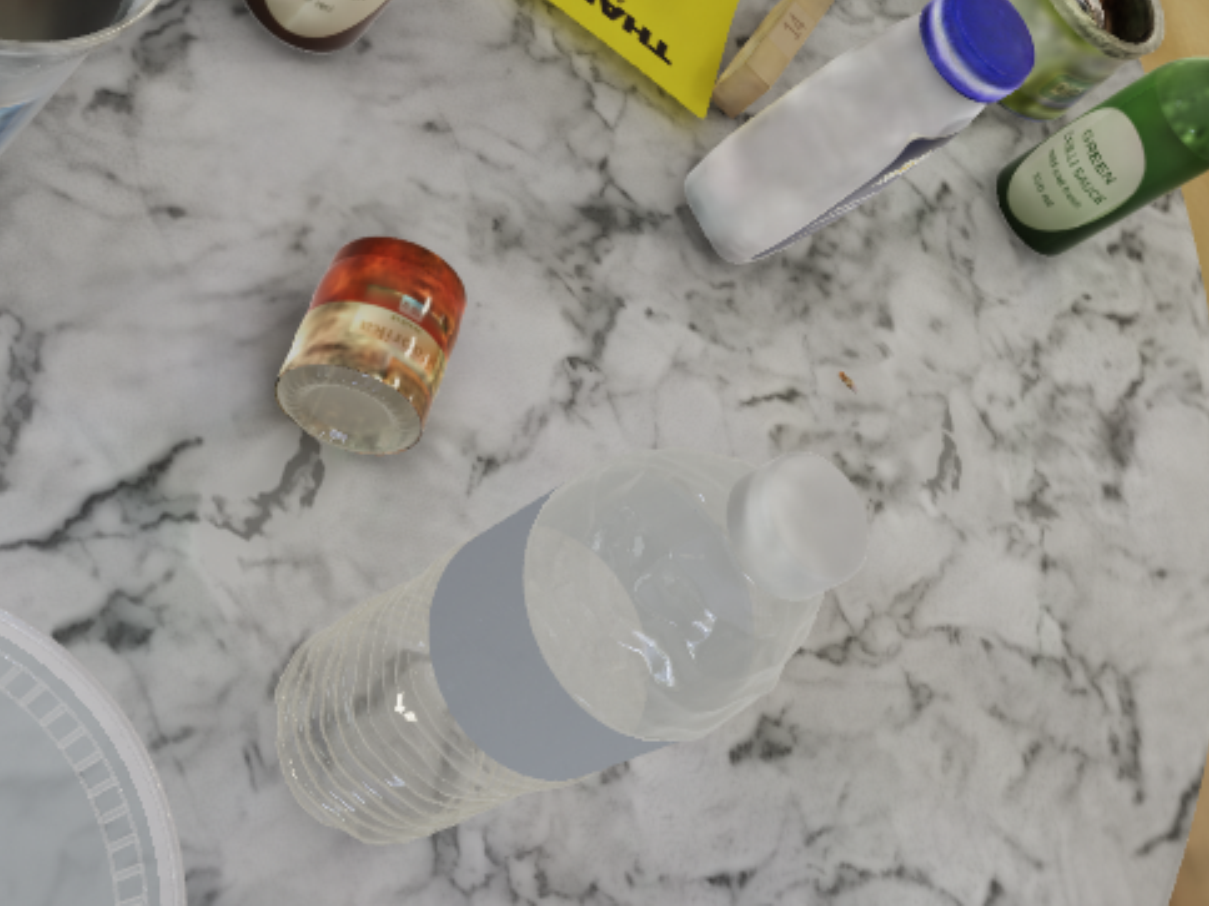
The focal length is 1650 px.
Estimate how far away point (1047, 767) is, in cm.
61.3
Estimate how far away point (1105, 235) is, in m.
0.785
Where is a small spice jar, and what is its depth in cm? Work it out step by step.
Pixel: (350, 393)
Endpoints: (333, 443), (420, 244)
Size in pixels = √((420 - 333)² + (443 - 244)²) = 217 px
True size ≈ 6.5 cm
Distance from the camera = focal length · true size / size in pixels = 1650 · 6.5 / 217 = 49.4 cm
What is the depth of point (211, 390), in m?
0.484
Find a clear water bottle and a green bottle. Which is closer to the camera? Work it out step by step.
Clear water bottle: at (433, 667), depth ≈ 37.8 cm
Green bottle: at (1042, 195), depth ≈ 72.4 cm
Compare the depths: 37.8 < 72.4
Closer to the camera: clear water bottle
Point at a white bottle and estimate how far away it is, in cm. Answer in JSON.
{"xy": [813, 148], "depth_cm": 56.5}
